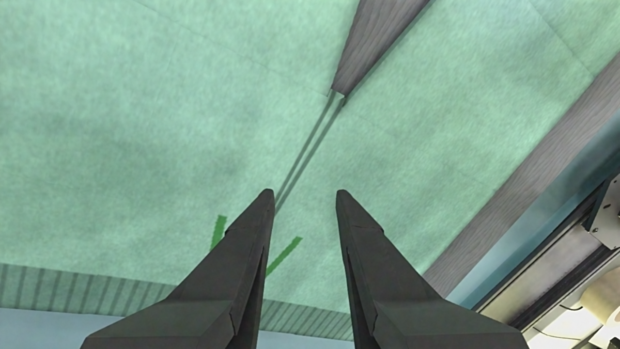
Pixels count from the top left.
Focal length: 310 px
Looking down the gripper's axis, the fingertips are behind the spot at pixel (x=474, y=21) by six centimetres.
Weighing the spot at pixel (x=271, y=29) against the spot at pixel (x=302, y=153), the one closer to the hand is the spot at pixel (x=302, y=153).
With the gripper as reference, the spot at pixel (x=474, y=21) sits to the right.
